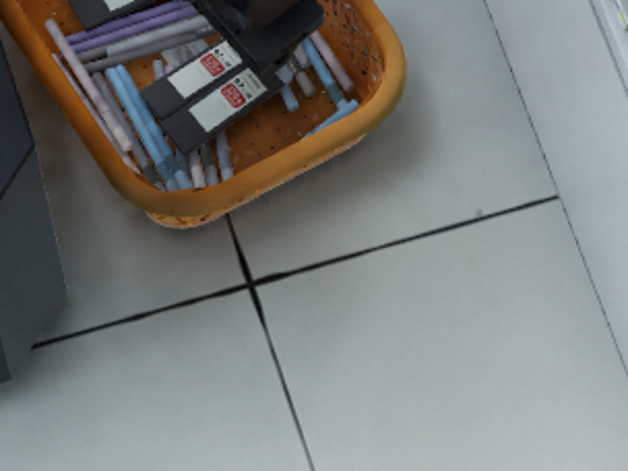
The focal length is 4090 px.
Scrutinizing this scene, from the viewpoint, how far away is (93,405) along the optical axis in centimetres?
308.4

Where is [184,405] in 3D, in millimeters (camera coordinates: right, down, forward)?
(-97, 128, 3080)

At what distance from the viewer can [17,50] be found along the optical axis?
3255 millimetres

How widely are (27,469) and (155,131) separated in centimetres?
30.1

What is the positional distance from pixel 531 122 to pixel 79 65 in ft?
1.177

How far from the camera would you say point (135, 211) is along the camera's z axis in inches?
124.83

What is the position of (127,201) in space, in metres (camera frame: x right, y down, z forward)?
(-0.145, -0.027, 3.176)

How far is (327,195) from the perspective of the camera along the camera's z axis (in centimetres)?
316.8

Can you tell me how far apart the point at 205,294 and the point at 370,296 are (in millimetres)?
127

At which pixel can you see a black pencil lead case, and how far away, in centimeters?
[180,79], 320.5 centimeters

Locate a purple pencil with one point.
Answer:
(153,23)

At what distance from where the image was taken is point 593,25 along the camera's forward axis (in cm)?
281.0

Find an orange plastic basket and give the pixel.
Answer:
[310,153]

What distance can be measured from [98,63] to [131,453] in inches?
13.57

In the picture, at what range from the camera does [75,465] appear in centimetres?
305.8

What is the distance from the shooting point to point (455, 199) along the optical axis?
3160 mm

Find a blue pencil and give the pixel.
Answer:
(158, 160)

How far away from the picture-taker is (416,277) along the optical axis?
3125 millimetres
